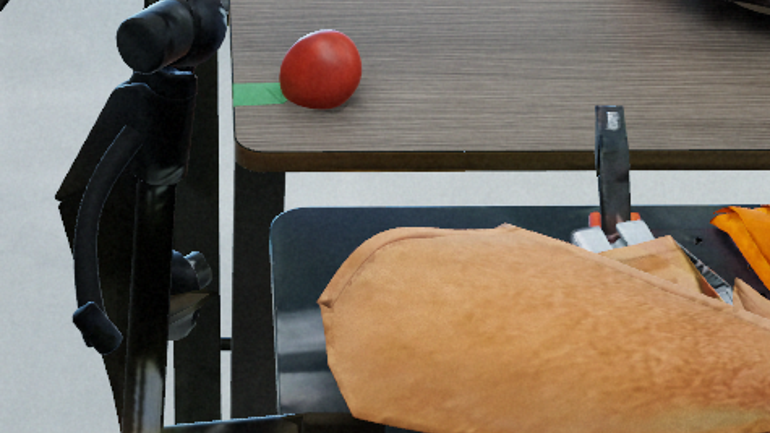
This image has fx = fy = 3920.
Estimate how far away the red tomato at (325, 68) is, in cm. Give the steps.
True size ≈ 4.6 cm
Edge pixels: (280, 68), (361, 68)
Apparent size = 361 − 280 = 81 px
Distance = focal length × true size / apparent size = 3920 × 4.6 / 81 = 222.6 cm
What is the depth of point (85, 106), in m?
3.56
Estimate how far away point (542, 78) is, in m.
2.27
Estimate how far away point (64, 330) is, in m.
3.22
